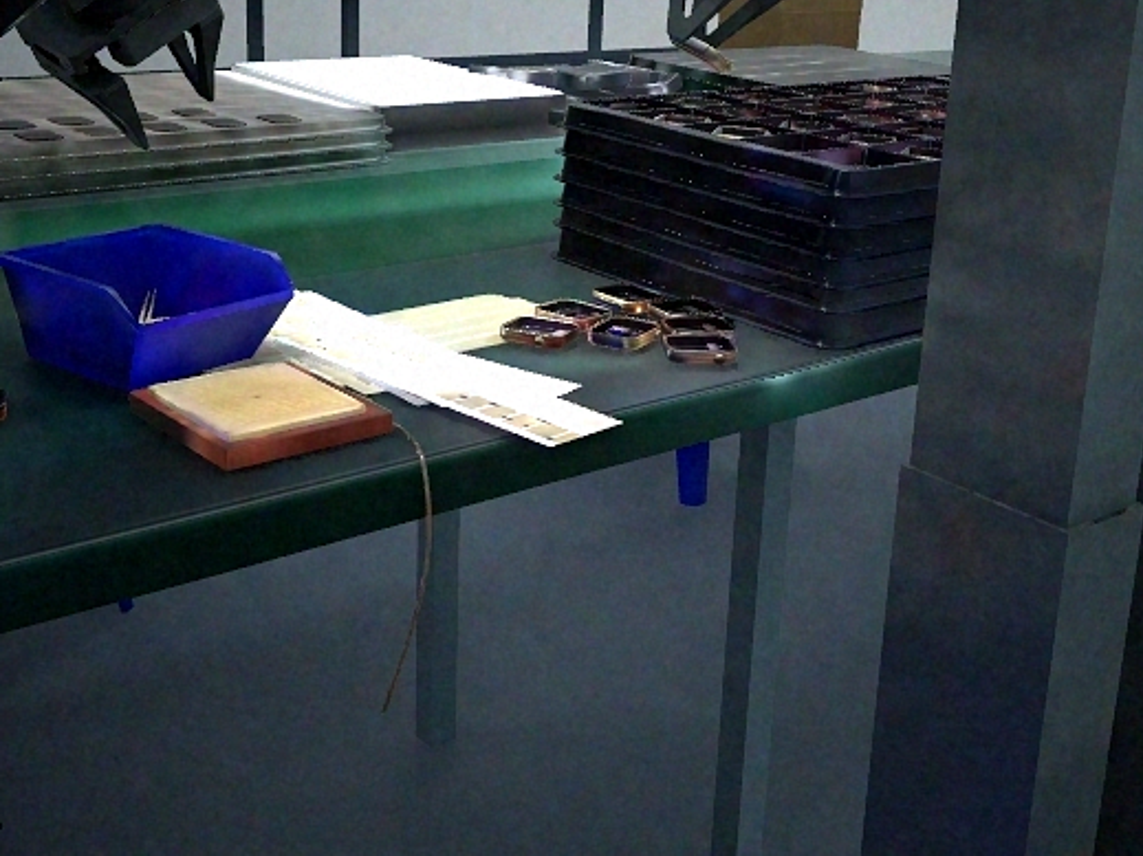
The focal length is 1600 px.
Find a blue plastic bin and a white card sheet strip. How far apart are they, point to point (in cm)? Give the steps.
Blue plastic bin: pixel (91, 291), depth ≈ 86.1 cm
White card sheet strip: pixel (485, 399), depth ≈ 89.5 cm
Offset across the image ≈ 21.6 cm
Depth offset = 89.5 - 86.1 = 3.4 cm
Distance = √(offset across the image² + depth offset²) = √(21.6² + 3.4²) = 21.9 cm
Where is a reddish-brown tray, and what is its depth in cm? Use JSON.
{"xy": [150, 412], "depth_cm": 83.7}
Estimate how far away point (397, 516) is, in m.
0.817
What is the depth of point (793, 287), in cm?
106.7
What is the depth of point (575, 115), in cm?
119.8
